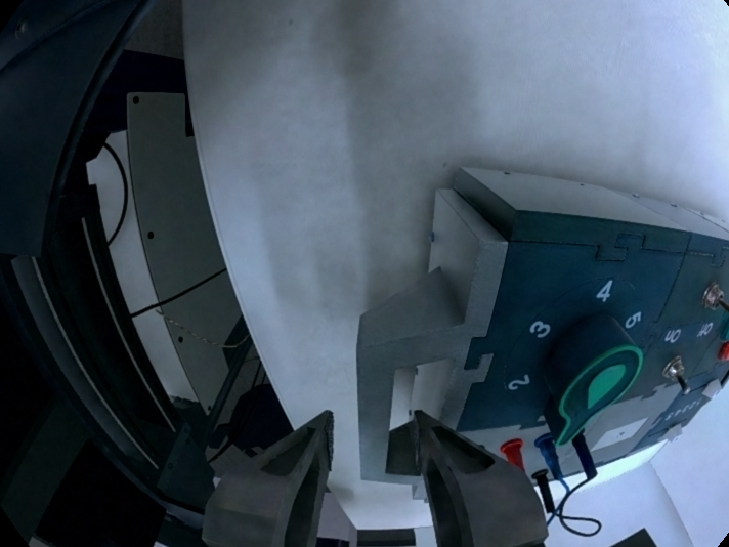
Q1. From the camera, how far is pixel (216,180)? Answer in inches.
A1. 6.5 in

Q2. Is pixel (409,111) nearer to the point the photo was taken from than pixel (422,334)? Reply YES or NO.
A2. NO

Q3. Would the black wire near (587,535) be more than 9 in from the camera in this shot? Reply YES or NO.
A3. NO

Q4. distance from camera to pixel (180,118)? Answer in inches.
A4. 11.0 in

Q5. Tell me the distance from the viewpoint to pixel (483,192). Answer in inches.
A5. 4.2 in

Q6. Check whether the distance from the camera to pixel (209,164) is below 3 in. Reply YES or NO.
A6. NO

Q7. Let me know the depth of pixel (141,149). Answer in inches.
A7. 8.9 in

